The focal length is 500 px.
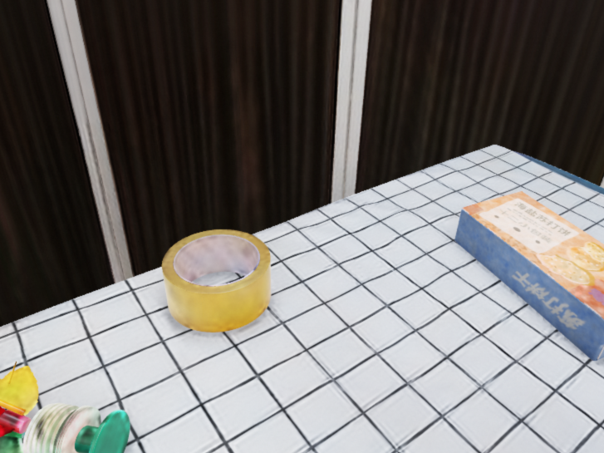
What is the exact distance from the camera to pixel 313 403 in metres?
0.387

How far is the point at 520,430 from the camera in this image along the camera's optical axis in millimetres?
366

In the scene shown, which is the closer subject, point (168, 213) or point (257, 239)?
point (257, 239)

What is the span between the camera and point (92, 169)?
1161mm

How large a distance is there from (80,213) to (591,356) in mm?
1055

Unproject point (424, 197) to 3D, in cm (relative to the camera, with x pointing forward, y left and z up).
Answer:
(65.6, -16.5, 3.9)

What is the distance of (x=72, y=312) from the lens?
1.538 feet

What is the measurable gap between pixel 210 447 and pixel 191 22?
81.8 cm

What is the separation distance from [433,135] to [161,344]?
75.6 centimetres

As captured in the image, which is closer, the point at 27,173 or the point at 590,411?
the point at 590,411

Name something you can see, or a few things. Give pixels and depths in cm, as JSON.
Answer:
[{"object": "yellow tape roll", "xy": [211, 244], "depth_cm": 49.8}]

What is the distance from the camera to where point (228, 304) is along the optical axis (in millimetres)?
433

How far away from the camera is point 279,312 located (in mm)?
470

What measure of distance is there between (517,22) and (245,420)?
2.815ft

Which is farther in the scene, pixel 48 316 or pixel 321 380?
pixel 48 316

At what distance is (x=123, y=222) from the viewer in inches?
49.66

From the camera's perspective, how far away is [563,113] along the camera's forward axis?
0.988 metres

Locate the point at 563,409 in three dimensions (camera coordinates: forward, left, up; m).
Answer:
(0.381, -0.207, -0.145)
